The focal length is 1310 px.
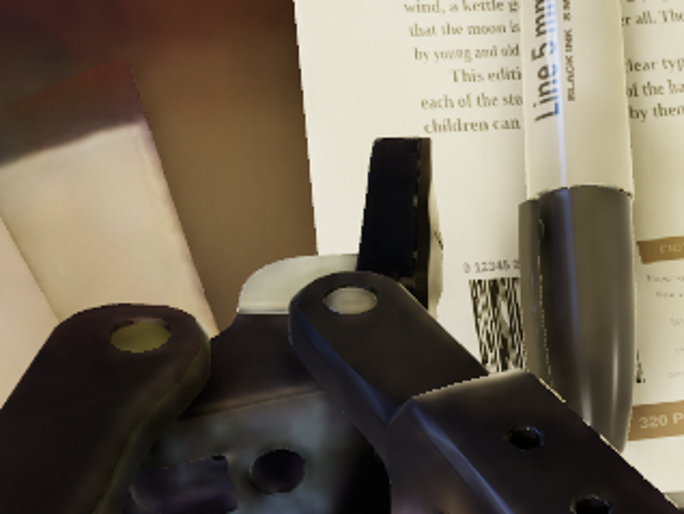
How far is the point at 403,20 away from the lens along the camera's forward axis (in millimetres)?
267

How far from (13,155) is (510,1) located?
11.2cm

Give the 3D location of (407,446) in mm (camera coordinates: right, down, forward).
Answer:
(5, 15, 100)

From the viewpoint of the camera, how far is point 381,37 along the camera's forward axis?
10.44 inches

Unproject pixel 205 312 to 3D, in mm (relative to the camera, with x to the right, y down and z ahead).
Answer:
(-29, 12, 280)

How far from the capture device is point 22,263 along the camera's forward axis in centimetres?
28.3

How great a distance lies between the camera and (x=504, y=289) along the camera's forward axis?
0.820ft

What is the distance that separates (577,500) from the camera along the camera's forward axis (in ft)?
0.289

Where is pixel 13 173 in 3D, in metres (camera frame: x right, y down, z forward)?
(-0.070, -0.018, 0.291)

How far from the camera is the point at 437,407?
9.7cm

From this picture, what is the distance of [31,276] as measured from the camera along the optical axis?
0.282 meters

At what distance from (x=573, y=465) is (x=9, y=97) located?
231 millimetres

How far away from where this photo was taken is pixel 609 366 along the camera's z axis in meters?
0.231

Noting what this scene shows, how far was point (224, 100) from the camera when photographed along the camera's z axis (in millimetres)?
295

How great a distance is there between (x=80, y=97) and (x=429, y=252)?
0.179 metres
